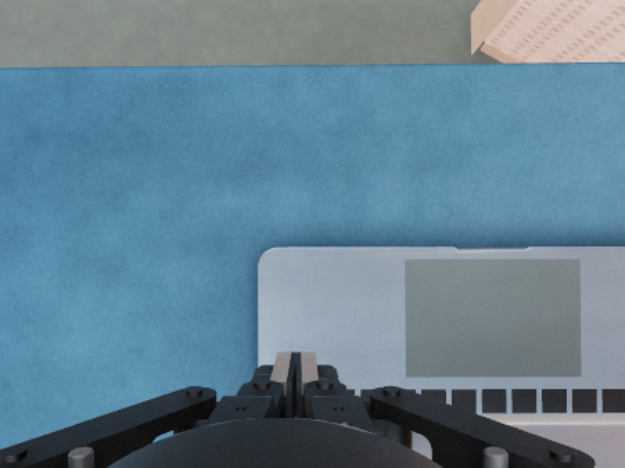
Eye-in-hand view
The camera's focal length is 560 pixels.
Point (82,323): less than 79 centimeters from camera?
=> Yep.
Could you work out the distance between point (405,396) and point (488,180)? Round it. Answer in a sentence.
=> Point (405,396) and point (488,180) sit about 24 centimeters from each other.
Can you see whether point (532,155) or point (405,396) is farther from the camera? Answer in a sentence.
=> Of point (532,155) and point (405,396), the one with the larger depth is point (532,155).
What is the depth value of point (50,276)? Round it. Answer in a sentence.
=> The distance between the camera and point (50,276) comes out to 35 centimeters.
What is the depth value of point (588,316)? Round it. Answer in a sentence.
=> The estimated depth of point (588,316) from the camera is 35 centimeters.
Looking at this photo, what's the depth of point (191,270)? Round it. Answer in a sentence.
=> From where the picture was taken, point (191,270) is about 36 centimeters away.
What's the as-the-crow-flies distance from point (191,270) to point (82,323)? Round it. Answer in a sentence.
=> As the crow flies, point (191,270) to point (82,323) is 8 centimeters.
